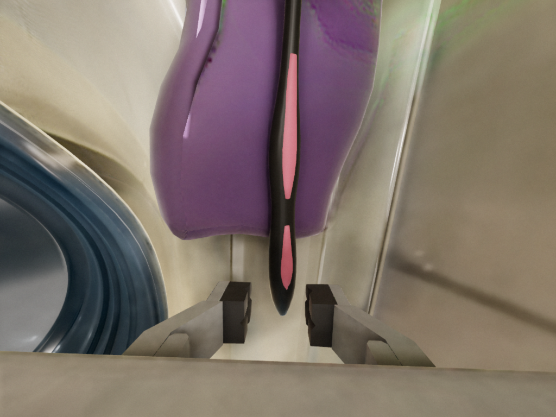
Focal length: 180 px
Measured from the camera, point (16, 350) is 184 mm away.
As the crow flies, point (550, 234) to point (121, 251) is 233 mm.
Measured in 3D, the distance from point (433, 208) to point (472, 203) is 15 mm.
From the viewpoint of this photo, point (430, 308) is 102 mm away.
Relative to the camera, point (433, 208) sits at a depth of 98 mm.
Looking at point (280, 137) and point (121, 251), the one further back is point (121, 251).
